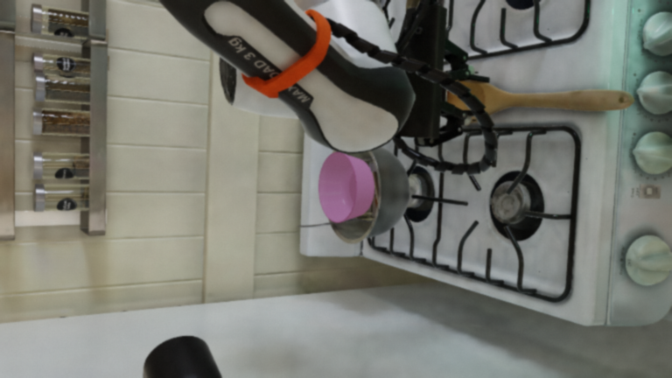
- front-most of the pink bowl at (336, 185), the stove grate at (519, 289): the stove grate
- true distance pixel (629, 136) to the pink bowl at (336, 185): 19.1 inches
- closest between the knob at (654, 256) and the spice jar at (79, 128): the knob
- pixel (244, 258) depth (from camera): 43.7 inches
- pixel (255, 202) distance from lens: 43.9 inches
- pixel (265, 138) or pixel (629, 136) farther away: pixel (265, 138)
